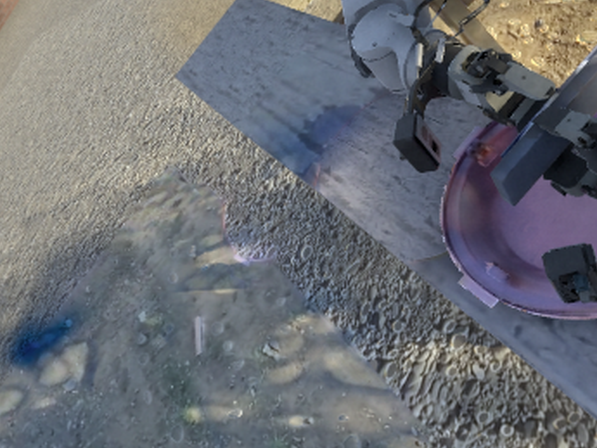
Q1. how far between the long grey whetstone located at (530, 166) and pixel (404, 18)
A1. 23.2 centimetres

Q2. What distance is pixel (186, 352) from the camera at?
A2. 206.0 centimetres

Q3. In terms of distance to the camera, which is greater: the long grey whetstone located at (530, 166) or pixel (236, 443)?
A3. pixel (236, 443)

